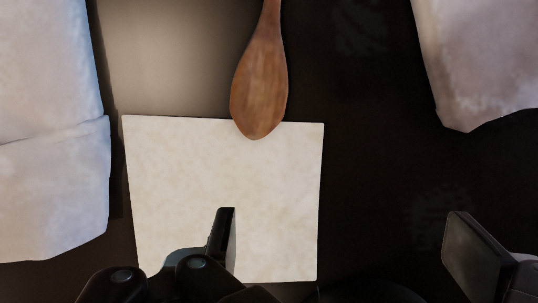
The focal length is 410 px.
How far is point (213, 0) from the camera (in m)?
0.317
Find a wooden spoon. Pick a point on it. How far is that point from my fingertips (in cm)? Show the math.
Where the fingertips would meet: at (335, 218), depth ≈ 16.9 cm
Wooden spoon: at (259, 96), depth ≈ 33.7 cm
Forward = object depth - fingertip depth = 33.7 - 16.9 = 16.8 cm
Right of the fingertips ≈ -3.5 cm
Down from the fingertips ≈ -7.2 cm
Total distance = √(forward² + right² + down²) = √(16.8² + (-3.5)² + (-7.2)²) = 18.6 cm
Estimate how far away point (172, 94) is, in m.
0.341
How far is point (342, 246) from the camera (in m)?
0.386
